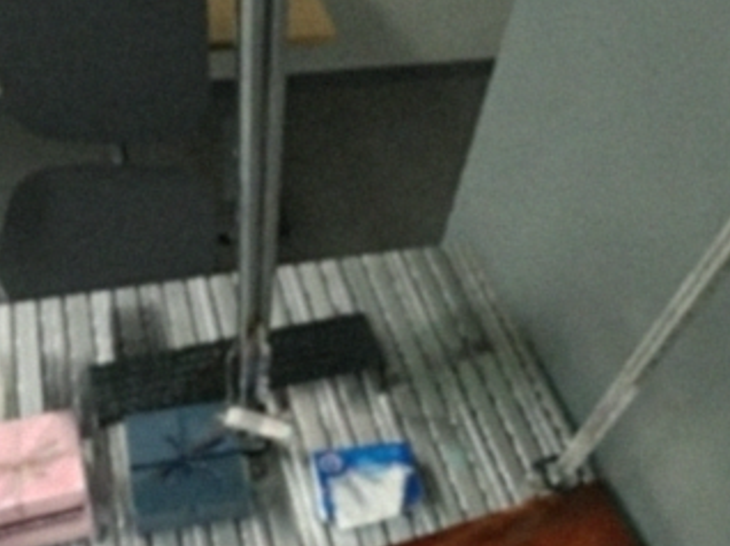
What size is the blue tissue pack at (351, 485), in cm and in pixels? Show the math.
True size ~ 14.2 cm
Edges: (316, 493), (415, 471)
Apparent size = sqrt((415 - 316)**2 + (493 - 471)**2) = 101 px
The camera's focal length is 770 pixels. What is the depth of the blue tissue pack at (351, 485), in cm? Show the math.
Depth = focal length * true size / apparent size = 770 * 14.2 / 101 = 108.3 cm
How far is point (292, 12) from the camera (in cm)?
189.9
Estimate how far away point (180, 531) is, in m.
1.063
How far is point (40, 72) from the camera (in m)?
1.653
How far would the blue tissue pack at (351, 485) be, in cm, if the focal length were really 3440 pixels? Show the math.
Depth = focal length * true size / apparent size = 3440 * 14.2 / 101 = 483.6 cm
